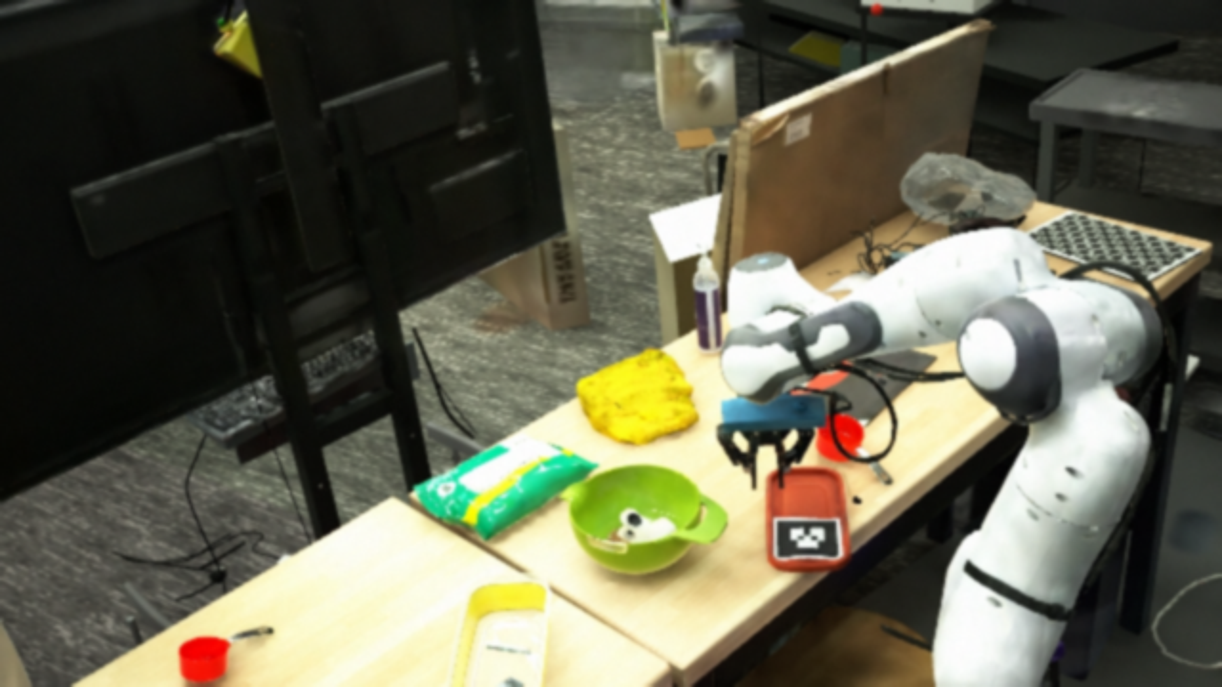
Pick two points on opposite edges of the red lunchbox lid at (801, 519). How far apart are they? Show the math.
True span: about 11.6 cm
Opposite edges: (766, 519), (847, 519)
Span in the image = 847 - 766 = 81 px
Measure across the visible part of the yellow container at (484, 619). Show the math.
True span: about 12.0 cm
Opposite edges: (456, 628), (549, 632)
Span in the image = sqrt((549 - 456)^2 + (632 - 628)^2) = 93 px
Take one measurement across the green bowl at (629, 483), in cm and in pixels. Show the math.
True span: about 19.0 cm
Opposite edges: (578, 543), (700, 490)
Span in the image = sqrt((700 - 578)^2 + (543 - 490)^2) = 133 px
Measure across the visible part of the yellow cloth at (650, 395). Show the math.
True span: about 18.0 cm
Opposite edges: (590, 422), (685, 381)
Span in the image = sqrt((685 - 590)^2 + (422 - 381)^2) = 103 px
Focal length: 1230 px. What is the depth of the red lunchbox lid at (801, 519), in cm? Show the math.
Depth = focal length * true span / span in the image = 1230 * 11.6 / 81 = 176.1 cm
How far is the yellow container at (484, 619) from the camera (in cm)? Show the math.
Depth = focal length * true span / span in the image = 1230 * 12.0 / 93 = 158.7 cm
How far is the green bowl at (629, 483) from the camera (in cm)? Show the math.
Depth = focal length * true span / span in the image = 1230 * 19.0 / 133 = 175.7 cm
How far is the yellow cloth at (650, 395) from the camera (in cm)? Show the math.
Depth = focal length * true span / span in the image = 1230 * 18.0 / 103 = 215.0 cm
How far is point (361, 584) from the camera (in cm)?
175.2
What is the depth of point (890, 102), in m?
2.46
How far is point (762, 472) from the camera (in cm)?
190.1
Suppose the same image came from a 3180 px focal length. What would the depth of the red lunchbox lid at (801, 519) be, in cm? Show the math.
Depth = focal length * true span / span in the image = 3180 * 11.6 / 81 = 455.4 cm
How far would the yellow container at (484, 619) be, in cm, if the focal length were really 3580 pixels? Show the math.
Depth = focal length * true span / span in the image = 3580 * 12.0 / 93 = 461.9 cm
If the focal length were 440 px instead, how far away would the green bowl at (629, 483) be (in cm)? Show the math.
Depth = focal length * true span / span in the image = 440 * 19.0 / 133 = 62.9 cm
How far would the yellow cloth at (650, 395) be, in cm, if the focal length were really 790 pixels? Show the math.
Depth = focal length * true span / span in the image = 790 * 18.0 / 103 = 138.1 cm
